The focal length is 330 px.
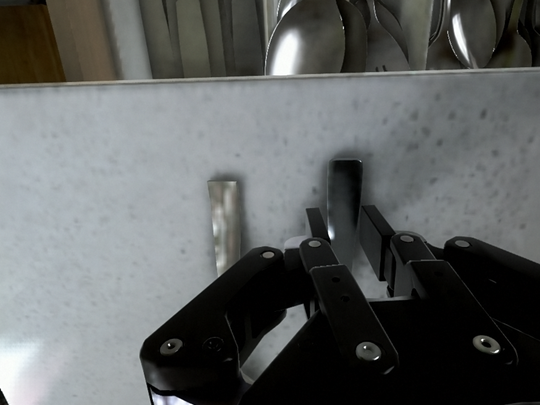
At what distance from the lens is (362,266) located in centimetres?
19.2

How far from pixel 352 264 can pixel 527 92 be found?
0.120 metres

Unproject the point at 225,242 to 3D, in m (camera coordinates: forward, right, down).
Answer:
(0.185, -0.024, 0.022)

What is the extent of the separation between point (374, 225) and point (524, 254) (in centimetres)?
10.9

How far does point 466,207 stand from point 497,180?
0.020 meters

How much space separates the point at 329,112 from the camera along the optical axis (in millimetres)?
159

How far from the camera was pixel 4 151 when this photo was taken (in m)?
0.178

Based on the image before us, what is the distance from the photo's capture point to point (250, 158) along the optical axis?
0.171 metres

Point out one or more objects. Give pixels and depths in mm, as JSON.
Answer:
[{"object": "spoon", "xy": [474, 41], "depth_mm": 266}, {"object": "table knife", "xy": [157, 53], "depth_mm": 297}]

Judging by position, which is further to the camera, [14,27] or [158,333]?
[14,27]

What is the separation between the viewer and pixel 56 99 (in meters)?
0.166

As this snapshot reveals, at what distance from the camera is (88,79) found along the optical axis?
233 mm

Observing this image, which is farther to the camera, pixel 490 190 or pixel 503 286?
pixel 490 190

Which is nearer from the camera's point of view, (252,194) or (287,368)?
(287,368)

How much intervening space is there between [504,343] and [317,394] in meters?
0.041

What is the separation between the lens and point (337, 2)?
0.822ft

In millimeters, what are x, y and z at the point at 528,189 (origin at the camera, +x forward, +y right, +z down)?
(168, 136, -7)

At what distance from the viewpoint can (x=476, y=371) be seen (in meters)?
0.067
